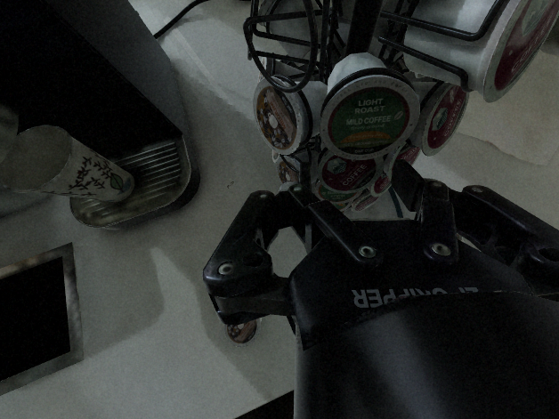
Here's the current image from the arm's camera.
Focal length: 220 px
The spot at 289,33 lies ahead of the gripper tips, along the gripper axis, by 5.2 cm.
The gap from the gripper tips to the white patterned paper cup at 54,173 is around 40.5 cm.
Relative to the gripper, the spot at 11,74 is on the left.
